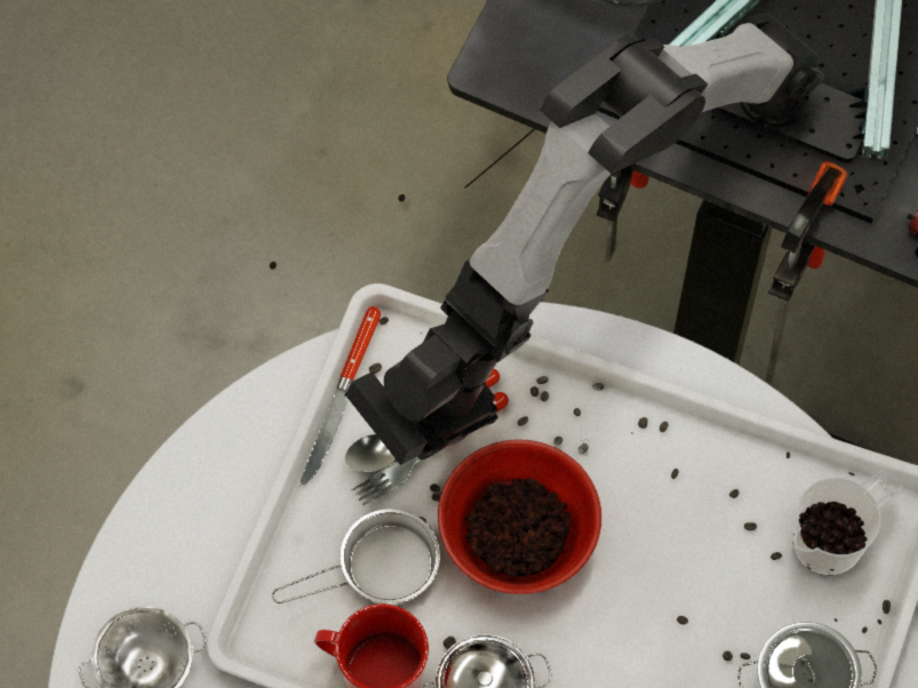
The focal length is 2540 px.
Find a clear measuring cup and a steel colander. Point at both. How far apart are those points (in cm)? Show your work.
Clear measuring cup: pixel (863, 496), depth ≈ 251.9 cm
Steel colander: pixel (136, 684), depth ≈ 254.9 cm
Gap across the image ≈ 74.7 cm
Depth gap = 254.9 - 251.9 = 3.0 cm
Total distance = √(gap across the image² + depth gap²) = √(74.7² + 3.0²) = 74.8 cm
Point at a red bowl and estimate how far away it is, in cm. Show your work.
Pixel: (456, 506)
Edges: (437, 516), (601, 516)
Size in pixels = 601 - 437 = 164 px
Actual size ≈ 16.3 cm
Depth = focal length · actual size / size in pixels = 2540 · 16.3 / 164 = 252.5 cm
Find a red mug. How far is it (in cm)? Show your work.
Pixel: (398, 644)
Edges: (345, 679), (421, 624)
Size in pixels = √((421 - 345)² + (679 - 624)²) = 94 px
Actual size ≈ 9.2 cm
Depth = focal length · actual size / size in pixels = 2540 · 9.2 / 94 = 248.6 cm
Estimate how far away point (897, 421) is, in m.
3.388
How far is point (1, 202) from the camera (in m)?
3.582
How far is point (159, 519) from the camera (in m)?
2.625
